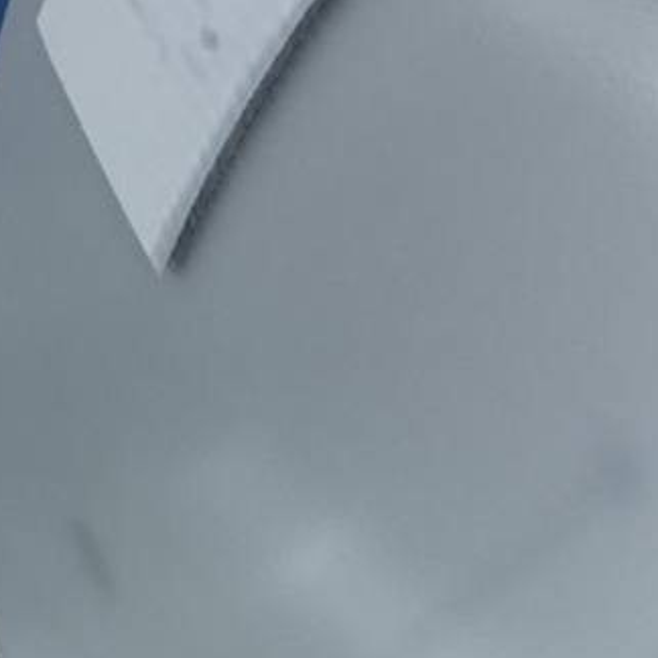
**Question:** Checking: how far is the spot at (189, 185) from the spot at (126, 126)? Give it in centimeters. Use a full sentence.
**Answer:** The straight-line distance between the spot at (189, 185) and the spot at (126, 126) is 3.8 cm.

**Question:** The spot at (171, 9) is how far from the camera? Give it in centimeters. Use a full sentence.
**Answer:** The image puts the spot at (171, 9) at a depth of 15.1 cm.

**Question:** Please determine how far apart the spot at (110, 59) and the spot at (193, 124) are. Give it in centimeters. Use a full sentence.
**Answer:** The distance separating the spot at (110, 59) and the spot at (193, 124) is roughly 5.3 cm.

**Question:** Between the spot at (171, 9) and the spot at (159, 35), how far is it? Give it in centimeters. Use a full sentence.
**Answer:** The spot at (159, 35) and the spot at (171, 9) are 0.8 cm apart.

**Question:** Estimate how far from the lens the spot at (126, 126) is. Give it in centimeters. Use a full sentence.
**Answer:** From where the picture was taken, the spot at (126, 126) is about 17.0 cm away.

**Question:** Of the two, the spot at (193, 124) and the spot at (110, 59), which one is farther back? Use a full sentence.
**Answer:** As for the spot at (193, 124) and the spot at (110, 59), the farther away is the spot at (110, 59).

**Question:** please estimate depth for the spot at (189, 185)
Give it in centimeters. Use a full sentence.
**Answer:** Measured from the camera, the spot at (189, 185) is 15.2 cm away.

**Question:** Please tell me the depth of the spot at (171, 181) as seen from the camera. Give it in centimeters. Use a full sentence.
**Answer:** Relative to the camera, the spot at (171, 181) sits at a depth of 15.8 cm.

